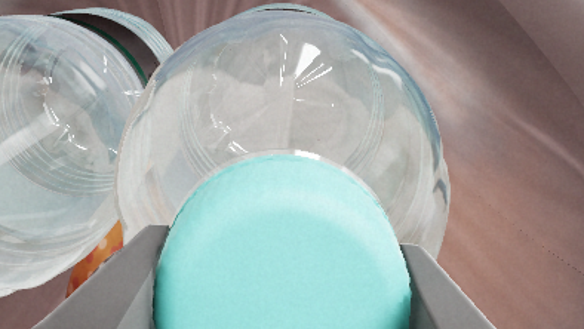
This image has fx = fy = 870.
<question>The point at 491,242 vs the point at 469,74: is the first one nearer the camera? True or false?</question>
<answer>False.</answer>
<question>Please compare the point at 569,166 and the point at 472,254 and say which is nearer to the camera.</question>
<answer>The point at 569,166.</answer>
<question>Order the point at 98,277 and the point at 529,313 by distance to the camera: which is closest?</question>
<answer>The point at 98,277.</answer>
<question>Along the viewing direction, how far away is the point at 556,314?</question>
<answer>6 inches.</answer>
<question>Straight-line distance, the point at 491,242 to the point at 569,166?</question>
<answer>3 inches.</answer>
